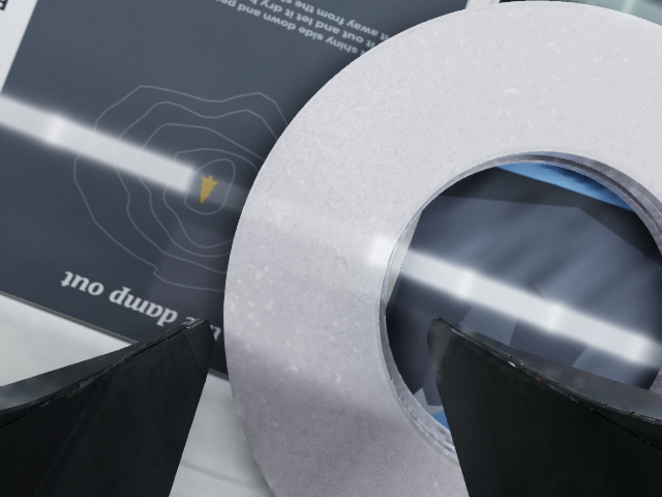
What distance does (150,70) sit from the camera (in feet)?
0.44

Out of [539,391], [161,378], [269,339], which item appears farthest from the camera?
[269,339]

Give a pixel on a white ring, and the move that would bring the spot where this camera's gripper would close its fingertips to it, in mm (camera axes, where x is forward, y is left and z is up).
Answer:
[408, 106], offset (3, -28, 65)

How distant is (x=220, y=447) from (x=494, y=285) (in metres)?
0.11

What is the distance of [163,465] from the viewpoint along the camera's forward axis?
88mm

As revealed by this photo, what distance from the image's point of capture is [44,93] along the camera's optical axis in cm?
13.2

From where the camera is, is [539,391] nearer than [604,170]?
Yes

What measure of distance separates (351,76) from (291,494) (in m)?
0.13

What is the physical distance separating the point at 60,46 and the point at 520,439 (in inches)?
7.09

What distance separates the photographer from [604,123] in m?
0.12

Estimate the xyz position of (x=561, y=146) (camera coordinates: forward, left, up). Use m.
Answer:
(0.118, -0.072, 0.032)

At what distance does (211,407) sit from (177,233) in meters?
0.06

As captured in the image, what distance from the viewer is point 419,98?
0.12m

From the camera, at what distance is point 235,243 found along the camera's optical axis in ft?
0.38

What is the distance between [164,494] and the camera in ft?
0.29

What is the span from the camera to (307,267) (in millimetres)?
116

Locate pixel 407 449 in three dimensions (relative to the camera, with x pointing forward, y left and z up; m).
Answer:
(0.115, -0.023, -0.062)

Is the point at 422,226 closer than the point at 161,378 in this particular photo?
No
